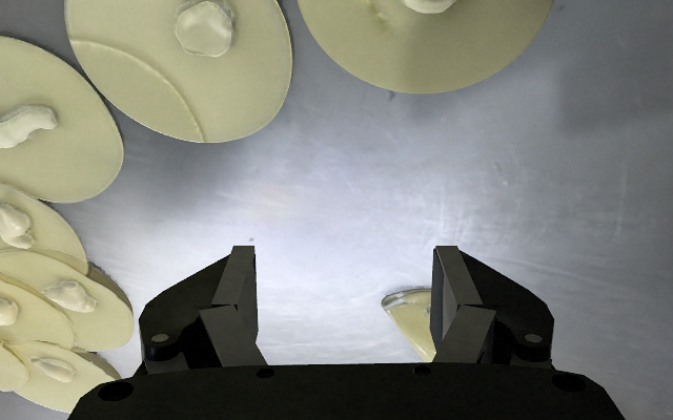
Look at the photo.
Prompt: How far does point (107,26) lie from the point of view of this shot in inches? Reply in plain English.
Response: Depth: 10.1 inches.

Prompt: What planar move lines the claw up with point (217,132), no forward motion in inches? Reply in plain English.
Response: Shift it 2.1 inches left and 0.9 inches up.

Prompt: What lateral and vertical jog brings the TCP onto the line toward point (107,26) in inches? Reply in plain English.
Response: Move the gripper 3.5 inches left and 2.6 inches up.

